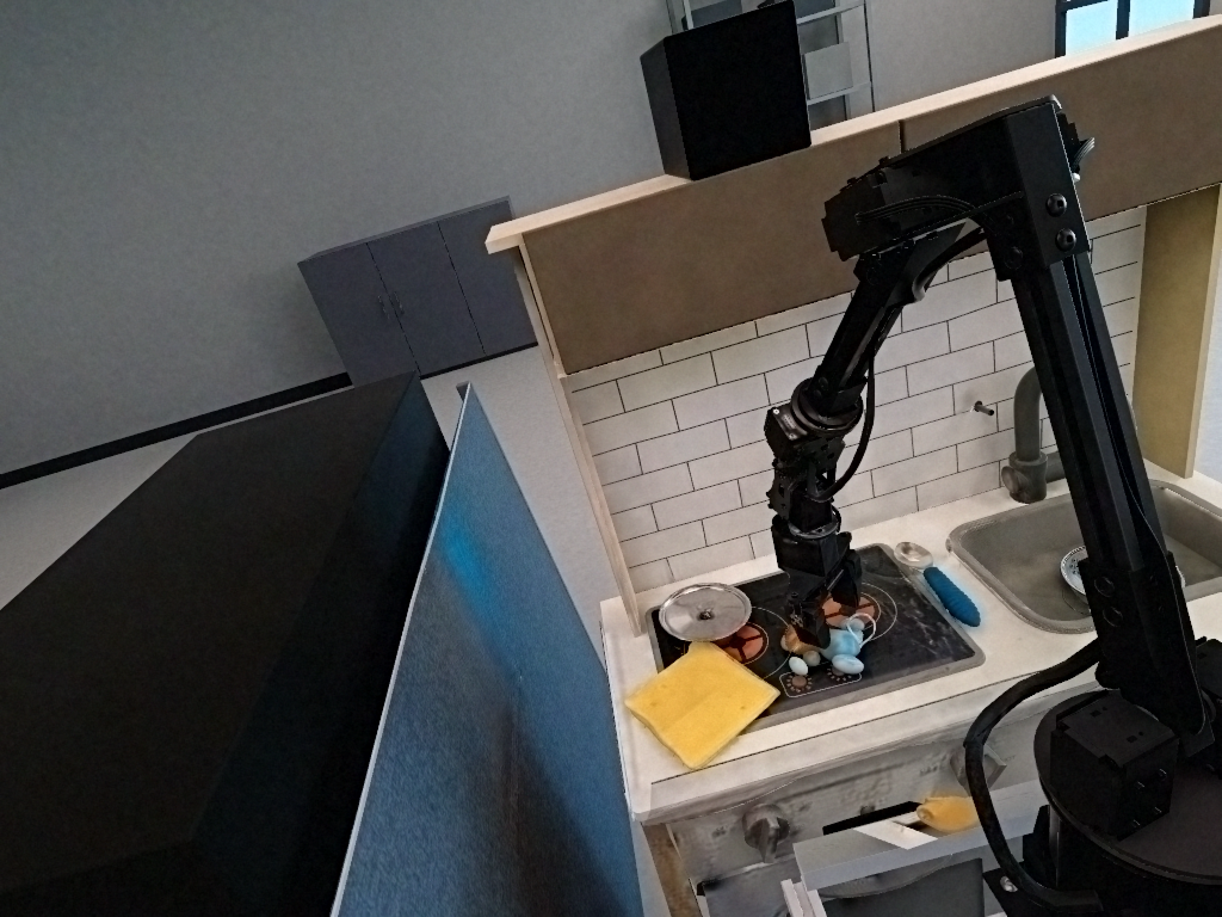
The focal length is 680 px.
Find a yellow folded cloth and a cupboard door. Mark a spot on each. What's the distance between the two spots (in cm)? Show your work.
Yellow folded cloth: at (713, 713), depth ≈ 60.6 cm
Cupboard door: at (753, 259), depth ≈ 53.9 cm
Difference across the image ≈ 38.3 cm
Depth difference = 60.6 - 53.9 = 6.7 cm
Straight-line distance = √(difference across the image² + depth difference²) = √(38.3² + 6.7²) = 38.9 cm
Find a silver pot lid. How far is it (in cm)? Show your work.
Pixel: (695, 613)
Edges: (658, 612), (750, 612)
Size in pixels = 750 - 658 = 92 px
Real size ≈ 9.5 cm
Distance from the camera = focal length × real size / size in pixels = 680 × 9.5 / 92 = 70.2 cm
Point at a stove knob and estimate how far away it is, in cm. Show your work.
Pixel: (760, 831)
Edges: (749, 846), (784, 815)
Size in pixels = √((784 - 749)² + (846 - 815)²) = 47 px
Real size ≈ 4.1 cm
Distance from the camera = focal length × real size / size in pixels = 680 × 4.1 / 47 = 59.3 cm
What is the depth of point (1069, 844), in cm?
32.7
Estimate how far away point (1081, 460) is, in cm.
29.0
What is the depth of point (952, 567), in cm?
70.2
